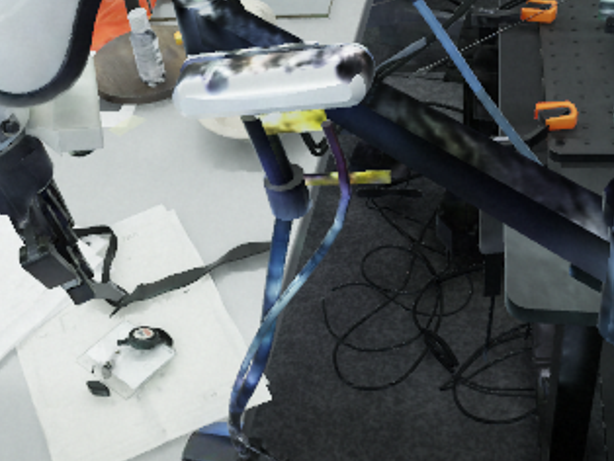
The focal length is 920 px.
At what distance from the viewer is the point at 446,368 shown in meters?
1.74

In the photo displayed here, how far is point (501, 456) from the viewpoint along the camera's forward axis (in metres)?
1.62

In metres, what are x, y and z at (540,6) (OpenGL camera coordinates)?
(0.267, 0.260, -1.101)

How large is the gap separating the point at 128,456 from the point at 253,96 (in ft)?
1.62

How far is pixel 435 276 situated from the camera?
1.89 m

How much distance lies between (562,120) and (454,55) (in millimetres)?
459

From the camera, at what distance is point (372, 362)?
1.78m

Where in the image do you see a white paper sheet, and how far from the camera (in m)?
(161, 411), 0.848 m

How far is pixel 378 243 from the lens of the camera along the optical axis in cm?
199.8

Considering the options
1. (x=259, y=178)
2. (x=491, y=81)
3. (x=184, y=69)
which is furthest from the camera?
(x=491, y=81)

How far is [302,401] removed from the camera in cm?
173.5

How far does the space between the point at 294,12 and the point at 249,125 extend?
2.902ft

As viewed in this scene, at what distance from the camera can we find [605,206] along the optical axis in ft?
1.14

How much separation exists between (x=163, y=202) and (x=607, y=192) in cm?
75.7

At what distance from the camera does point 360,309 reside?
73.82 inches

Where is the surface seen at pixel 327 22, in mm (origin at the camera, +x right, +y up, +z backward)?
(27, 288, -1278)

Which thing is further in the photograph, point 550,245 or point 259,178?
point 259,178

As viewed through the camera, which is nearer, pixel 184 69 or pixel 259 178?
pixel 184 69
